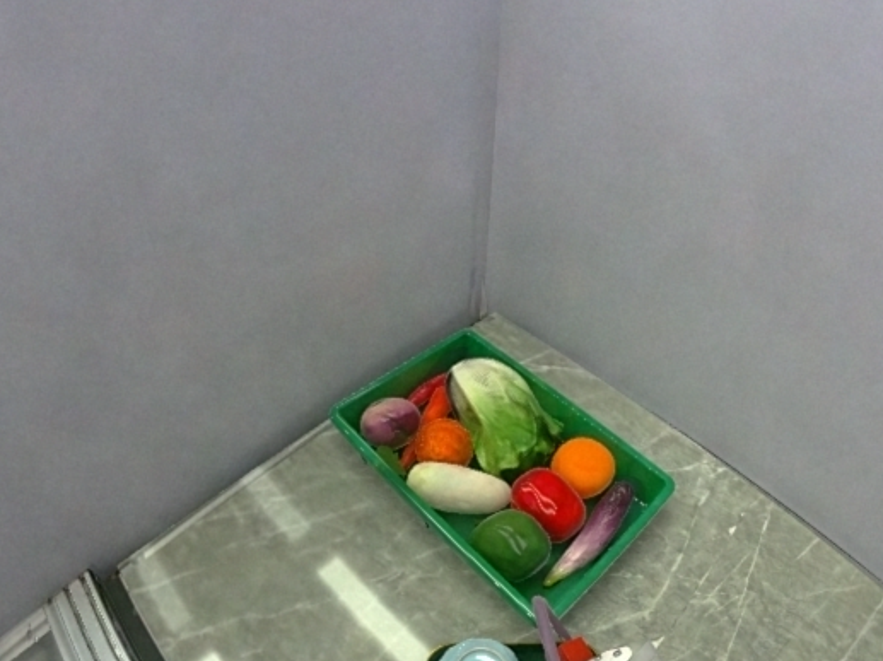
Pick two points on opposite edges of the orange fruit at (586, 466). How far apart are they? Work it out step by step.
Real size ≈ 7.4 cm
Edge pixels: (563, 445), (607, 486)
Size in the image = √((607 - 563)² + (486 - 445)²) = 60 px
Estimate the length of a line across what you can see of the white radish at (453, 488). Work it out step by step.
Real size ≈ 12.2 cm
Edge pixels: (408, 477), (508, 502)
Size in the image = √((508 - 408)² + (502 - 477)²) = 103 px
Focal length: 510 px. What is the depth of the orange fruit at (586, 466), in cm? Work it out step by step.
Depth = focal length · real size / size in the image = 510 · 7.4 / 60 = 62.9 cm
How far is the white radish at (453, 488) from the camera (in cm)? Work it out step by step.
Depth = focal length · real size / size in the image = 510 · 12.2 / 103 = 60.4 cm
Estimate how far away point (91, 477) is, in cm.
48.1
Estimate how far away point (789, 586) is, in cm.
52.3
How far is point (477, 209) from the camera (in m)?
0.722
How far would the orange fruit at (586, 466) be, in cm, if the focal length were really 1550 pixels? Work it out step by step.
Depth = focal length · real size / size in the image = 1550 · 7.4 / 60 = 191.2 cm
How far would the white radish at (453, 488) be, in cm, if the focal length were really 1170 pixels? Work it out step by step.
Depth = focal length · real size / size in the image = 1170 · 12.2 / 103 = 138.6 cm
